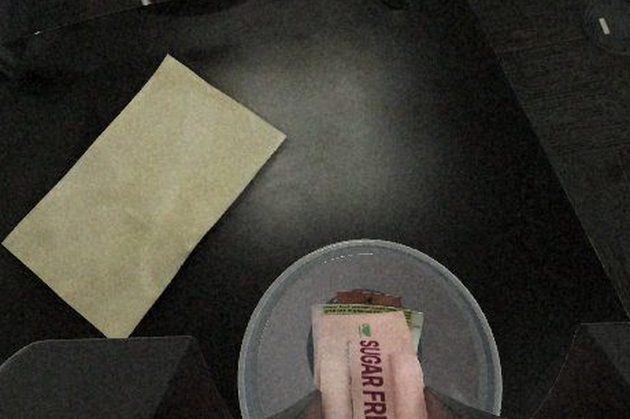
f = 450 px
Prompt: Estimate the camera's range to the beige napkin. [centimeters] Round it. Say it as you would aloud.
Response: Thirty centimetres.

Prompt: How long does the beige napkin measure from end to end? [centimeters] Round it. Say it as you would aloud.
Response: Sixteen centimetres.

